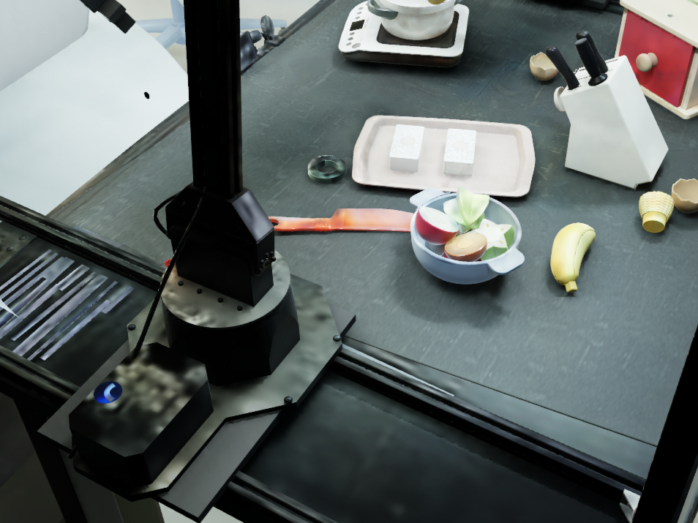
**Question:** What depth would a depth sensor at the camera report for the yellow banana at x=572, y=246? Round it.
**Answer:** 40 in

**Question:** What depth would a depth sensor at the camera report for the white block at x=407, y=146? Round it.
**Answer:** 46 in

**Question:** Which is closer: the green food at x=470, y=210, the point at x=170, y=457?
**Answer:** the point at x=170, y=457

